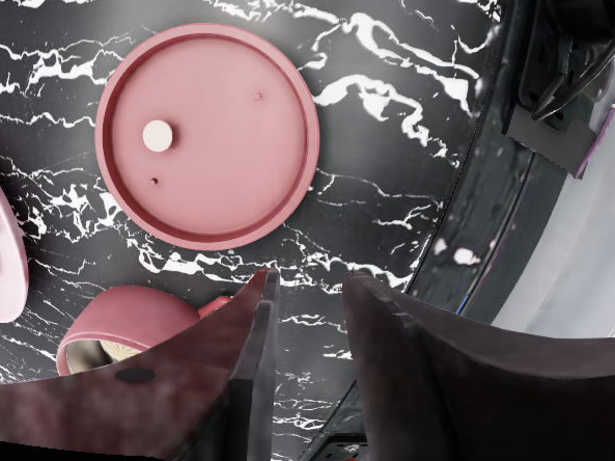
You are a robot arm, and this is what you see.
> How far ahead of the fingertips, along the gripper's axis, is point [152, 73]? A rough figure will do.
13 cm
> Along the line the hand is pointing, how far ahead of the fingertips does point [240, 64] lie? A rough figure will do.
13 cm
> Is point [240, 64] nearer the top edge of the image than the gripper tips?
yes
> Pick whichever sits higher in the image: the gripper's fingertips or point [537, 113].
point [537, 113]
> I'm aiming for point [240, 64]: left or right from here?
left
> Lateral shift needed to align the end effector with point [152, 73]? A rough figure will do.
left: 9 cm
